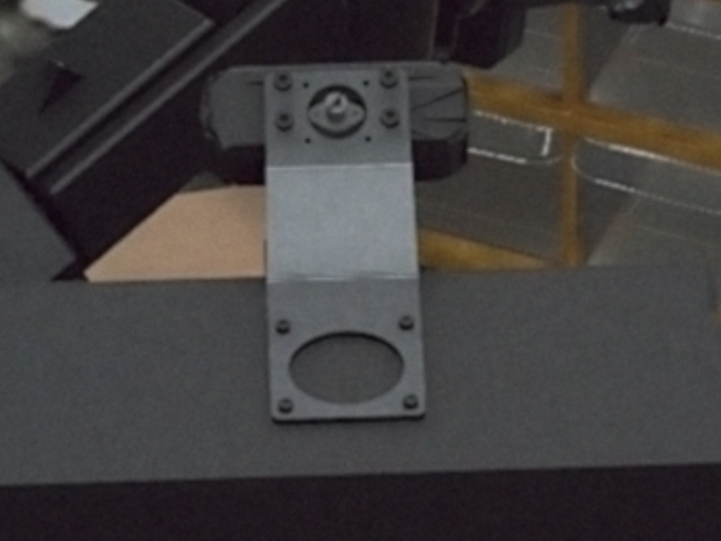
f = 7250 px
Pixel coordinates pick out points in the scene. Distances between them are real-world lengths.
The spot at pixel (251, 154) from the spot at pixel (98, 521), distance? No need to be exact. Spell it out.
Answer:
sixteen centimetres
Give me the direct distance from the spot at pixel (514, 50) to the spot at pixel (340, 104). No need to be exact. Spell it out.
Answer:
fifty-six centimetres
What's the depth to the spot at pixel (436, 394)? No need to be exact. Spell it out.
Answer:
two hundred forty-eight centimetres
Give me the direct distance from the spot at pixel (436, 394) to the spot at pixel (77, 61). No need to be exact. Spell it out.
Answer:
forty-eight centimetres
At what distance from the camera does the spot at pixel (251, 154) appear? No need to be exact. Spell it out.
Answer:
two hundred fifty-four centimetres
What's the range from the camera to the spot at pixel (514, 50)? No need to be exact. Spell it out.
Answer:
three hundred eight centimetres
depth of the spot at pixel (98, 521)
No need to be exact. Spell it out.
Answer:
two hundred forty-five centimetres
